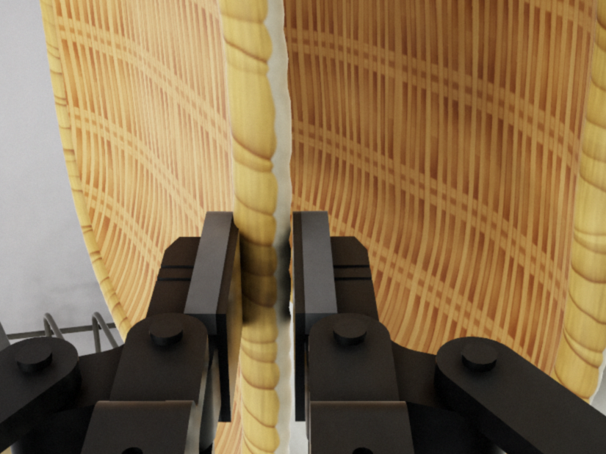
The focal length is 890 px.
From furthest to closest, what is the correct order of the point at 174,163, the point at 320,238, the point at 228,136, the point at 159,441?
the point at 174,163
the point at 228,136
the point at 320,238
the point at 159,441

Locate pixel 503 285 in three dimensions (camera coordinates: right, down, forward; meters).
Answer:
(0.054, 0.016, 0.242)

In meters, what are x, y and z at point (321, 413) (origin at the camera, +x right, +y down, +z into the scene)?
(0.002, 0.023, 0.109)

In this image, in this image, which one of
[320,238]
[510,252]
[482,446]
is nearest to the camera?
[482,446]

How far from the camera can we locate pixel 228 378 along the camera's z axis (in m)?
0.145

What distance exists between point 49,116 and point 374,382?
1.364 ft

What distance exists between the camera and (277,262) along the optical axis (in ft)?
0.537

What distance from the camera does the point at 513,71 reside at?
0.222 meters

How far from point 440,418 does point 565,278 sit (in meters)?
0.091

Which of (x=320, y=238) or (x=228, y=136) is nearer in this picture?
(x=320, y=238)

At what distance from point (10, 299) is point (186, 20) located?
39.9cm

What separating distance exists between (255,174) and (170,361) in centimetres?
4.1

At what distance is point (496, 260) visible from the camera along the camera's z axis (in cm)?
24.5

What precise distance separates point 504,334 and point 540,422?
13.0 cm

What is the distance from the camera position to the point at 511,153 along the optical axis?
0.230 m

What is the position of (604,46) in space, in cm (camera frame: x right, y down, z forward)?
(5.8, -3.5, 17.3)

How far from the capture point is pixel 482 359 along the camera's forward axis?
12.5 centimetres

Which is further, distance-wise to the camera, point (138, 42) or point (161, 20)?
point (138, 42)

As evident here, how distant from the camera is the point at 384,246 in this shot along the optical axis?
29.6 centimetres

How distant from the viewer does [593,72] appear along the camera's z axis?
6.98 inches

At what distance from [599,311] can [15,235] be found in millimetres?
425

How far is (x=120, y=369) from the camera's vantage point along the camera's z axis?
125 mm

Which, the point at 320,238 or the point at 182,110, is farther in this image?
the point at 182,110
